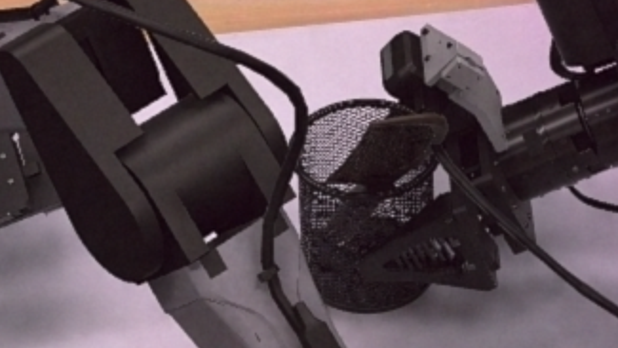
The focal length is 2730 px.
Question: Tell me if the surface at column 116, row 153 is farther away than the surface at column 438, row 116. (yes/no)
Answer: no

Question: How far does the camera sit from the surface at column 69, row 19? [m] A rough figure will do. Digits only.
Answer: 1.3

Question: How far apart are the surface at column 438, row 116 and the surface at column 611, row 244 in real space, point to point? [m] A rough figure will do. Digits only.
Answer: 0.2

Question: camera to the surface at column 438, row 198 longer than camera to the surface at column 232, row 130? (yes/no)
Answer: yes

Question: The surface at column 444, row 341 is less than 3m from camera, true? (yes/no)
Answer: yes

